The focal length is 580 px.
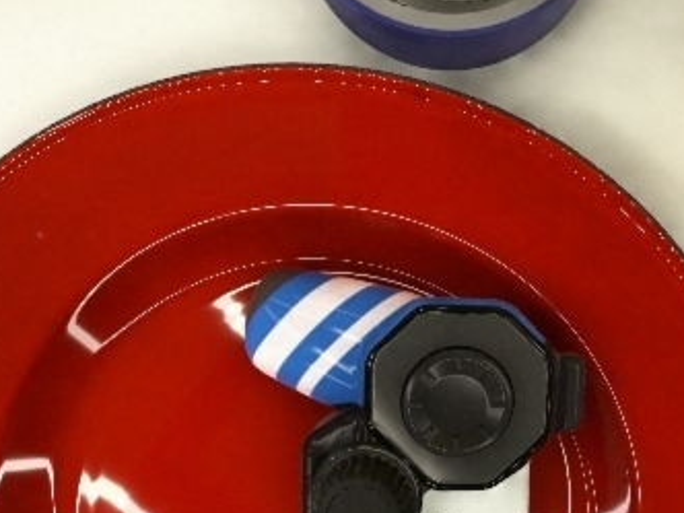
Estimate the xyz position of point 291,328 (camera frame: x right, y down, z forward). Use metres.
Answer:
(-0.012, 0.019, 0.153)

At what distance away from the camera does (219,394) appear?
0.181 m

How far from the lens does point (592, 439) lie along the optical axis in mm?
157

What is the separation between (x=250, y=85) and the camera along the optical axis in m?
0.161

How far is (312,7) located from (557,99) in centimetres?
7.5

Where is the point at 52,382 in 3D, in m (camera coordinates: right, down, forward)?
(-0.082, 0.039, 0.185)

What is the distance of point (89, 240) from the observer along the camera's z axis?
0.176m

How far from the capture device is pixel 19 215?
17.4cm

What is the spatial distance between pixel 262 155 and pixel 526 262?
76 millimetres

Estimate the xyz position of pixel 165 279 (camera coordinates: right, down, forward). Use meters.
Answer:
(-0.049, 0.008, 0.181)

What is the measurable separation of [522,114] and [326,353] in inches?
3.52

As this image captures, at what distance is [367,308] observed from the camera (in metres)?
0.146

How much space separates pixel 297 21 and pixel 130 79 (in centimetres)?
5.1

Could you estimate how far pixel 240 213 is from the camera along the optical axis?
0.172m

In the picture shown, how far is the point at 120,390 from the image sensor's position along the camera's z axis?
0.187 meters

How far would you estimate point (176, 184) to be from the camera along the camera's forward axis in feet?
0.561
